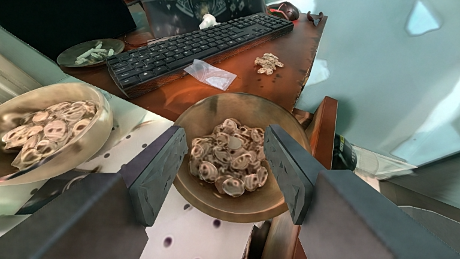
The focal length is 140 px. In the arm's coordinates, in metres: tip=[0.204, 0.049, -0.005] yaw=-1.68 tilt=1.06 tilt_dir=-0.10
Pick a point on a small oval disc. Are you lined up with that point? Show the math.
Small oval disc: pixel (262, 172)
Going straight down, the gripper lands at: (227, 170)
Offset right in the picture ≈ 0.026 m
Offset up in the picture ≈ -0.001 m
Picture right, in the arm's axes = (cos(yaw), sin(yaw)) = (cos(-1.68), sin(-1.68)) = (-0.109, -0.994)
Picture up, in the arm's axes = (-sin(yaw), cos(yaw)) = (0.994, -0.109)
Move = offset right · picture right + offset up · picture up = 0.026 · (-0.109, -0.994) + (-0.001) · (0.994, -0.109) = (-0.004, -0.026) m
New position = tip + move = (0.204, 0.049) + (-0.004, -0.026) = (0.200, 0.023) m
Length of the move = √((-0.004)² + (-0.026)²) = 0.026 m
Lined up (within 0.02 m)? 0.026 ≥ 0.02, so no
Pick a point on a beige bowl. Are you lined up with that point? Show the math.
Beige bowl: pixel (72, 92)
Going straight down, the gripper lands at: (227, 170)
Offset right in the picture ≈ -0.164 m
Offset up in the picture ≈ 0.081 m
Picture right, in the arm's axes = (cos(yaw), sin(yaw)) = (cos(-1.68), sin(-1.68)) = (-0.109, -0.994)
Picture up, in the arm's axes = (-sin(yaw), cos(yaw)) = (0.994, -0.109)
Move = offset right · picture right + offset up · picture up = -0.164 · (-0.109, -0.994) + 0.081 · (0.994, -0.109) = (0.098, 0.154) m
New position = tip + move = (0.204, 0.049) + (0.098, 0.154) = (0.302, 0.203) m
Length of the move = √(0.098² + 0.154²) = 0.183 m
Lined up (within 0.02 m)? 0.183 ≥ 0.02, so no
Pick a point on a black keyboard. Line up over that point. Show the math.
Black keyboard: pixel (231, 39)
Going straight down, the gripper lands at: (227, 170)
Offset right in the picture ≈ 0.008 m
Offset up in the picture ≈ 0.305 m
Picture right, in the arm's axes = (cos(yaw), sin(yaw)) = (cos(-1.68), sin(-1.68)) = (-0.109, -0.994)
Picture up, in the arm's axes = (-sin(yaw), cos(yaw)) = (0.994, -0.109)
Move = offset right · picture right + offset up · picture up = 0.008 · (-0.109, -0.994) + 0.305 · (0.994, -0.109) = (0.302, -0.041) m
New position = tip + move = (0.204, 0.049) + (0.302, -0.041) = (0.506, 0.008) m
Length of the move = √(0.302² + (-0.041)²) = 0.305 m
Lined up before the move (within 0.02 m)? 0.305 ≥ 0.02, so no
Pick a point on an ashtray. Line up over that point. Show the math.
Ashtray: pixel (114, 45)
Going straight down, the gripper lands at: (227, 170)
Offset right in the picture ≈ -0.264 m
Offset up in the picture ≈ 0.312 m
Picture right, in the arm's axes = (cos(yaw), sin(yaw)) = (cos(-1.68), sin(-1.68)) = (-0.109, -0.994)
Picture up, in the arm's axes = (-sin(yaw), cos(yaw)) = (0.994, -0.109)
Move = offset right · picture right + offset up · picture up = -0.264 · (-0.109, -0.994) + 0.312 · (0.994, -0.109) = (0.339, 0.228) m
New position = tip + move = (0.204, 0.049) + (0.339, 0.228) = (0.543, 0.277) m
Length of the move = √(0.339² + 0.228²) = 0.409 m
Lined up before the move (within 0.02 m)? 0.409 ≥ 0.02, so no
